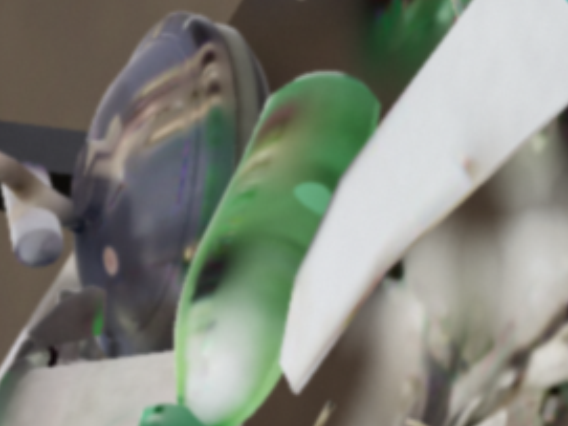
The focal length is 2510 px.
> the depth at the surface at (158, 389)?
About 116.0 centimeters
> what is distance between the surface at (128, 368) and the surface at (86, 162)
About 11.5 centimeters
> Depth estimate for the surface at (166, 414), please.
About 109.2 centimeters
